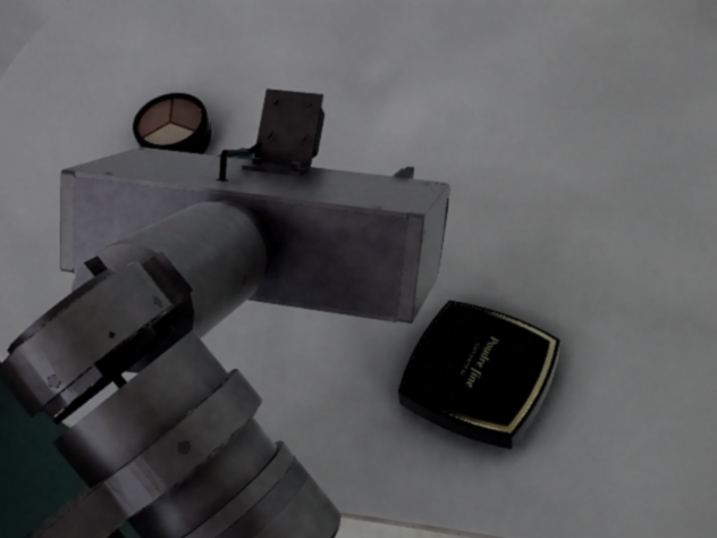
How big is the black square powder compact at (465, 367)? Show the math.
True size ≈ 7.1 cm
Opposite edges: (415, 347), (544, 399)
Size in pixels = √((544 - 415)² + (399 - 347)²) = 139 px
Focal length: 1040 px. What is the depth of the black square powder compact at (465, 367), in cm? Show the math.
Distance = focal length · true size / size in pixels = 1040 · 7.1 / 139 = 53.1 cm
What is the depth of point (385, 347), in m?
0.573
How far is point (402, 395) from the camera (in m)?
0.536
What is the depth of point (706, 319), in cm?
54.8
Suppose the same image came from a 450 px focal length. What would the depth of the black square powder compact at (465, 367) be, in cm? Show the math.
Distance = focal length · true size / size in pixels = 450 · 7.1 / 139 = 23.0 cm
